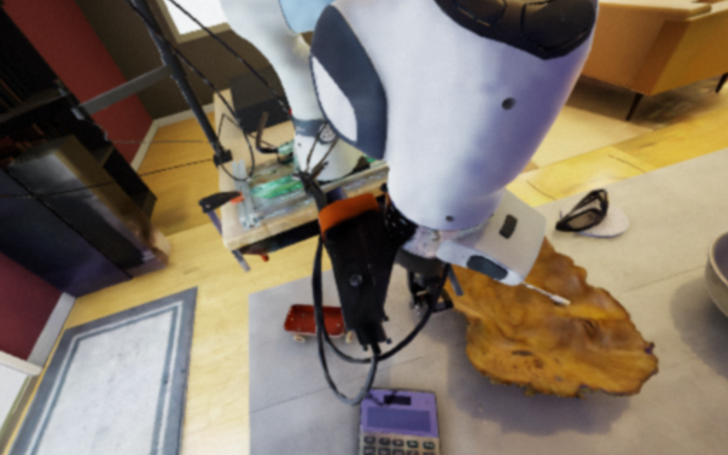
The scene depth at the large black box located at (120, 241) is 59.1 inches.
The black sunglasses located at (575, 221) have a depth from the camera of 21.9 inches.
In the comparison between the surface at (478, 353) and the white round coaster located at (614, 215), the closer to the camera is the surface at (478, 353).
The surface at (259, 332) has a depth from the camera of 19.3 inches.
From the lens, the surface at (314, 216) is about 27.8 inches away.
Looking through the camera, the surface at (209, 211) is about 26.1 inches away.
